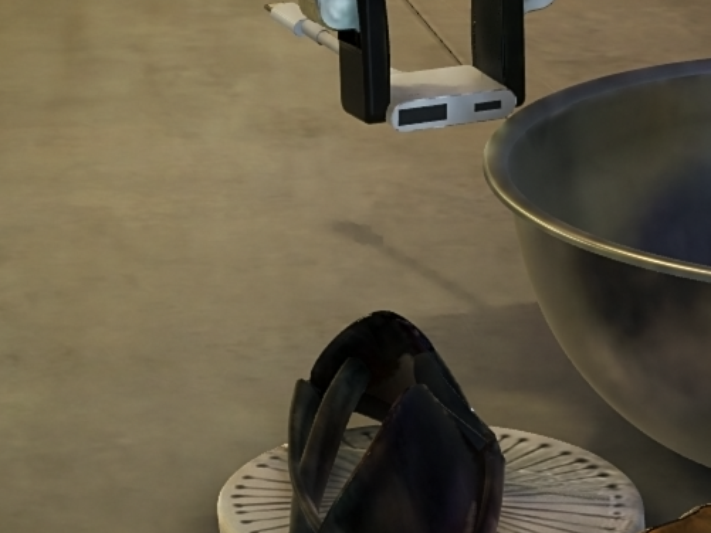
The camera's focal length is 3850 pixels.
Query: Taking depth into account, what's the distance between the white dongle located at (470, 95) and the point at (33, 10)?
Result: around 356mm
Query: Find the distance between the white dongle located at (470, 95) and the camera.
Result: around 1069mm
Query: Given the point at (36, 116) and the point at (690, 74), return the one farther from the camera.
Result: the point at (36, 116)
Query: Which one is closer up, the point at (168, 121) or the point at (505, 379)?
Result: the point at (505, 379)
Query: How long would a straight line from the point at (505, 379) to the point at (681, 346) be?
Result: around 127mm
